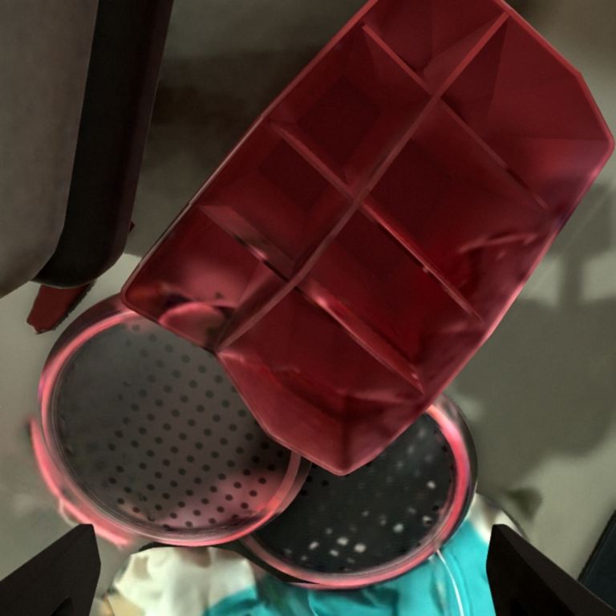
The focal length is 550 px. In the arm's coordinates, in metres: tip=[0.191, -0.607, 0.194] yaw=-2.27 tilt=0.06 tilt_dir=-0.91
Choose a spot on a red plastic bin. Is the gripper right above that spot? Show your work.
Red plastic bin: at (294, 295)
Going straight down, the gripper lands at: (298, 258)
Error right in the picture ≈ -0.002 m
Error up in the picture ≈ -0.027 m
Picture right, in the arm's axes = (cos(yaw), sin(yaw)) = (cos(-2.27), sin(-2.27)) = (-0.644, -0.765)
Picture up, in the arm's axes = (-sin(yaw), cos(yaw)) = (0.765, -0.644)
Move = error right · picture right + error up · picture up = -0.002 · (-0.644, -0.765) + (-0.027) · (0.765, -0.644) = (-0.019, 0.019) m
New position = tip + move = (0.191, -0.607) + (-0.019, 0.019) = (0.172, -0.588) m
Distance to move = √((-0.019)² + 0.019²) = 0.027 m
Lined up (within 0.02 m)? 0.027 ≥ 0.02, so no
